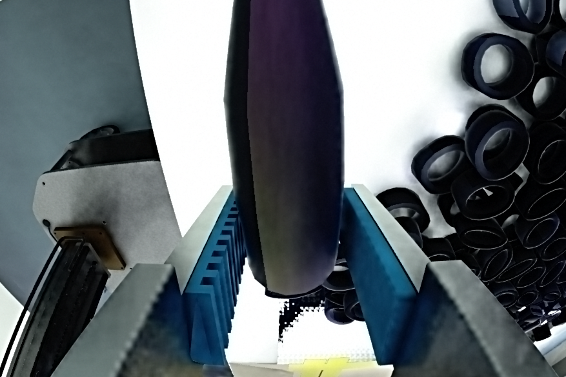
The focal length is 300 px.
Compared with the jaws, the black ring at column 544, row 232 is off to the right.
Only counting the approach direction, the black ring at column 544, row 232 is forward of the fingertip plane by 6.1 centimetres.
